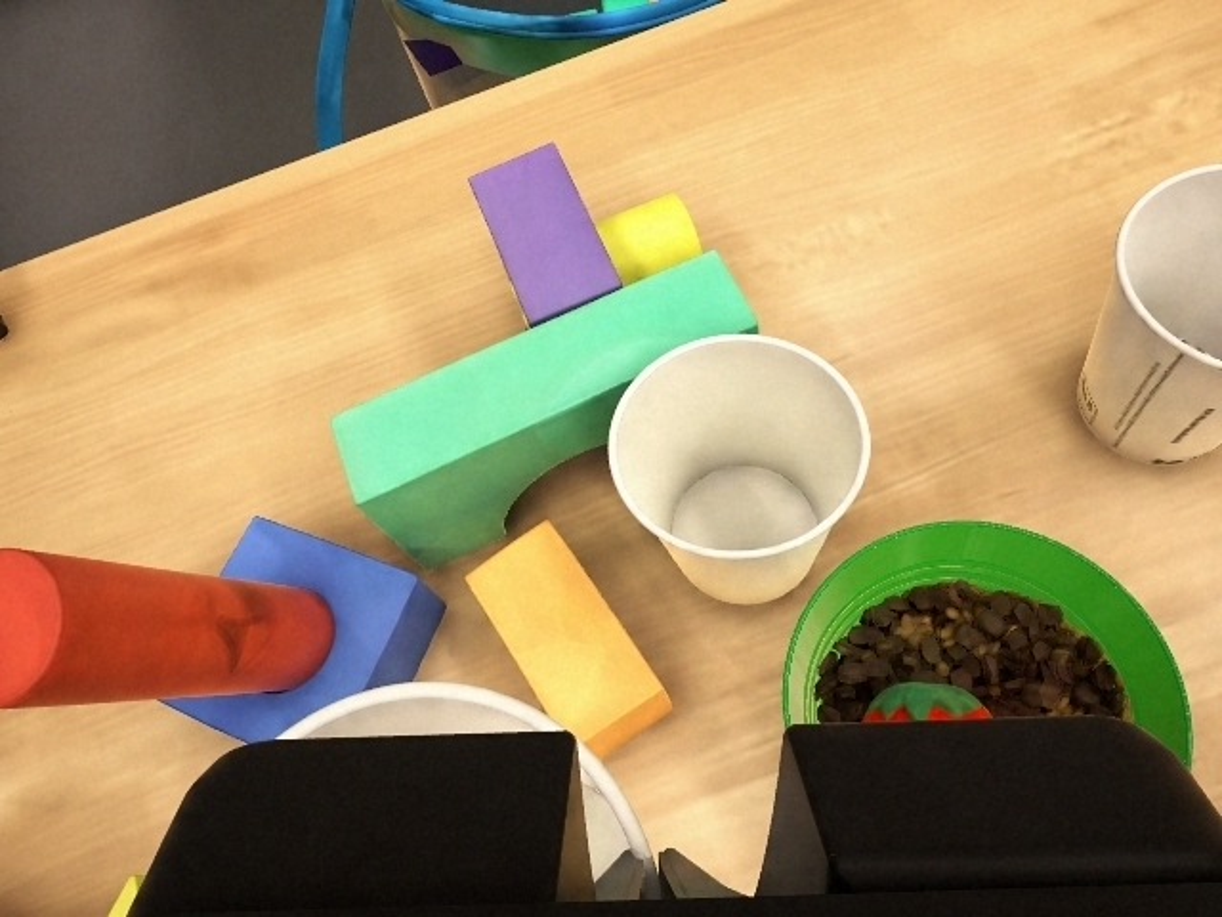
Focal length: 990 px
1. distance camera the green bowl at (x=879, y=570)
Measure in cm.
34 centimetres
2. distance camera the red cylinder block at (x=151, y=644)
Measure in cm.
26 centimetres
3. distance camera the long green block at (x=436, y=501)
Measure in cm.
36 centimetres
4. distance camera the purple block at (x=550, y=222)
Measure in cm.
37 centimetres
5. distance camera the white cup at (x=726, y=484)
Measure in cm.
39 centimetres
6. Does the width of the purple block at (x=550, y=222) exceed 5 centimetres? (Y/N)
N
